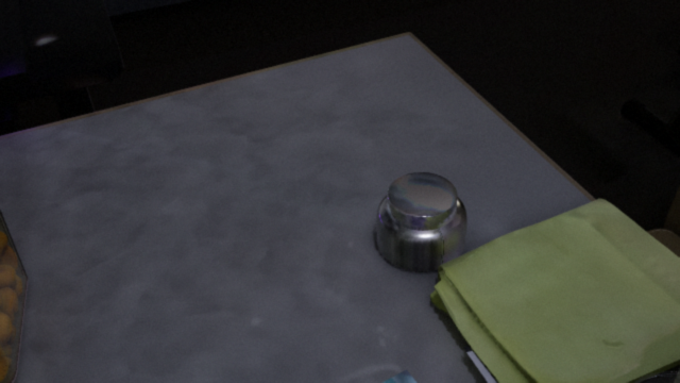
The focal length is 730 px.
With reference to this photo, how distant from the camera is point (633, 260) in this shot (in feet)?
2.005

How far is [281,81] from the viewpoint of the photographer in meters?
0.907

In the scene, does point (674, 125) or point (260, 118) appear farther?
point (674, 125)

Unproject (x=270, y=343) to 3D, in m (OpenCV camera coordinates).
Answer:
(-0.057, 0.124, 0.594)

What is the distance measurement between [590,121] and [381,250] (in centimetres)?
161.2

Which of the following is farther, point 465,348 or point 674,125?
point 674,125

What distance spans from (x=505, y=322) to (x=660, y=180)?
1.496 meters

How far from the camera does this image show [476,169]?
2.471 feet

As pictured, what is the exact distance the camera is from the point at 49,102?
7.620 feet

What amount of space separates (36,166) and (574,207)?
1.864 ft

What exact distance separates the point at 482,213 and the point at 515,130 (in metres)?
0.146

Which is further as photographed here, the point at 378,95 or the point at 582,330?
the point at 378,95

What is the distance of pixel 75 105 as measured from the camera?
1367 millimetres

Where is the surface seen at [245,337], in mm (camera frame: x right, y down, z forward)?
(-78, 121, 600)

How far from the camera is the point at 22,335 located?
61.4cm

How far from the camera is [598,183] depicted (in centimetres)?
188.5

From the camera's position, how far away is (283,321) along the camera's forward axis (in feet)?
2.004
